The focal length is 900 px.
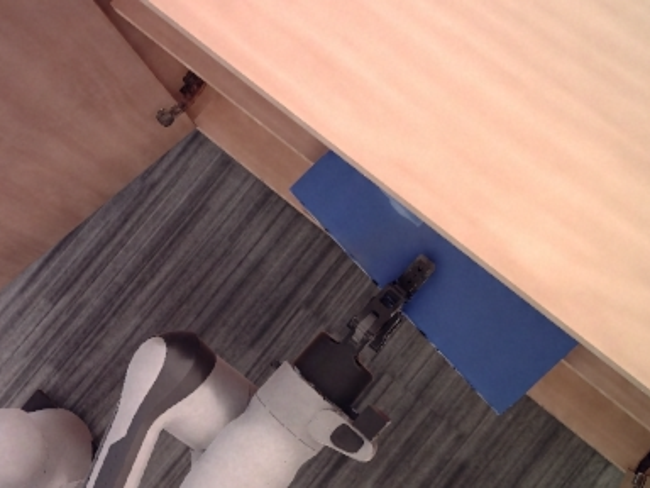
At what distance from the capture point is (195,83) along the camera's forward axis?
1365mm

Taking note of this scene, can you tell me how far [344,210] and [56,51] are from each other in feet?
1.30

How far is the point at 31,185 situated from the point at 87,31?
0.29m

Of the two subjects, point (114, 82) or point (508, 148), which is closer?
point (508, 148)

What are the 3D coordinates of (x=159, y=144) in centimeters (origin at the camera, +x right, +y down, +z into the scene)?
(-26.3, -15.8, 143.6)

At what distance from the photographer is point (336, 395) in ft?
2.96

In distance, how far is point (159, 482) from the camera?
4.689 feet

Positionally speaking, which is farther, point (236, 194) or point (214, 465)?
point (236, 194)

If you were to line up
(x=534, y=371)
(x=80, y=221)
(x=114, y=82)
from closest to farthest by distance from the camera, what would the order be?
(x=534, y=371)
(x=114, y=82)
(x=80, y=221)

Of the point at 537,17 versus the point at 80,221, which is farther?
the point at 80,221

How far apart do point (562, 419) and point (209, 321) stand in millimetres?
570

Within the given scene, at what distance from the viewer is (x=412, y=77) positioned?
57.1cm

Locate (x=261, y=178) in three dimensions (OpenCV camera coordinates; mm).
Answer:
(-103, -106, 1462)

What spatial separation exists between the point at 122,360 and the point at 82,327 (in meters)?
0.09

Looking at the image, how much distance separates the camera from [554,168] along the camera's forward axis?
550mm

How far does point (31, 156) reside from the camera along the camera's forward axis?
1197 millimetres

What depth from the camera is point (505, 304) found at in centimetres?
90.9

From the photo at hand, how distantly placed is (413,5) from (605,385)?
0.50m

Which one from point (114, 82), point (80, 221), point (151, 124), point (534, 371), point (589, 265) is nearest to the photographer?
point (589, 265)

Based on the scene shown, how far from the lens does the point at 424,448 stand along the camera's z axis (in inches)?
54.80

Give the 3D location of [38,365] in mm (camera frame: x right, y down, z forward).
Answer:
(-473, 200, 1485)

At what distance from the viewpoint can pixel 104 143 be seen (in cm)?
130.4
